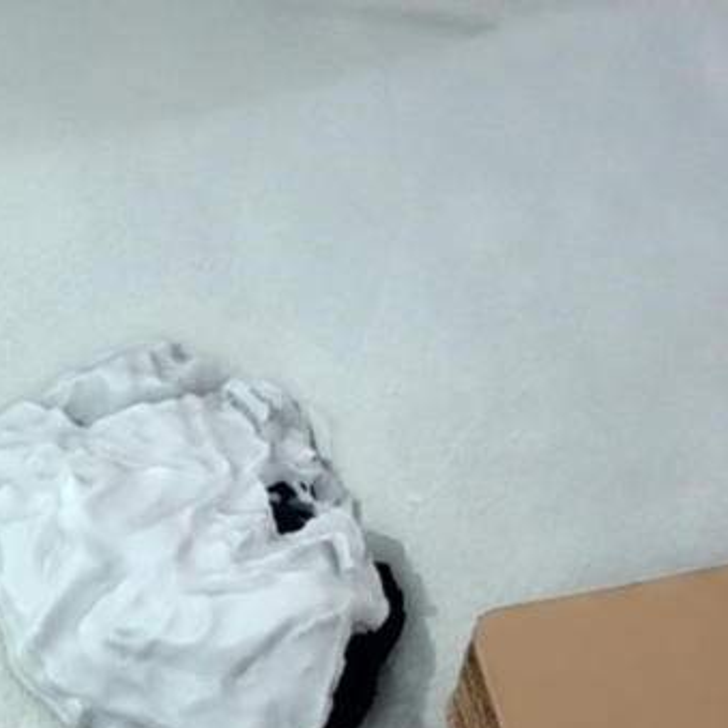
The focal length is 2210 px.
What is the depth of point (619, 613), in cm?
164.0
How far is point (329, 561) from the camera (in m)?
1.729
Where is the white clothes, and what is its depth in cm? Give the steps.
Position in the image: (95, 583)
Opposite edges: (8, 658), (353, 520)
Size in pixels = sqrt((353 - 8)**2 + (658 - 520)**2) = 372 px
Physical size ~ 28.9 cm
Depth = focal length * physical size / size in pixels = 2210 * 28.9 / 372 = 171.7 cm
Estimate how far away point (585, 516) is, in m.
1.876
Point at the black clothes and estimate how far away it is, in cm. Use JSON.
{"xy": [359, 653], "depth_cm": 176.6}
